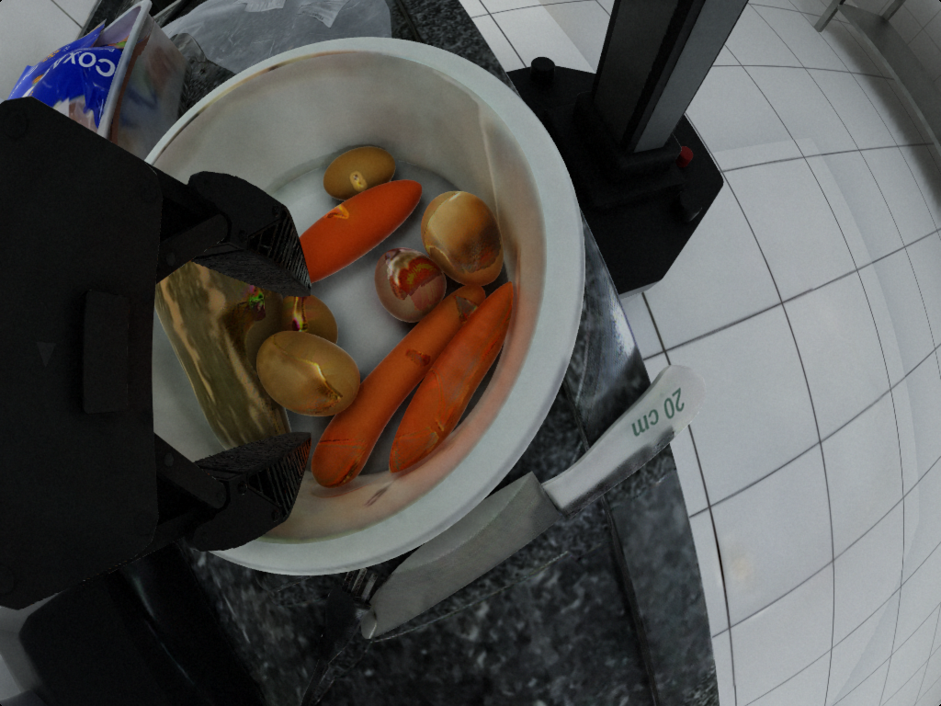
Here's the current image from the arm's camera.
Before approaching the white handled knife seen at <611, 453>, the arm must first move 15.1 cm right and 4.4 cm down.
The end-effector-frame vertical offset from the gripper line to the orange carrot seen at <344, 443> comes out to 4.0 cm down.
Depth-wise, along the approach, the carrot seen at <366, 208> lies in front of the fingers by 1.6 cm.
Looking through the wrist camera, the vertical separation between the gripper's forward line and the carrot seen at <366, 208> is 8.7 cm up.
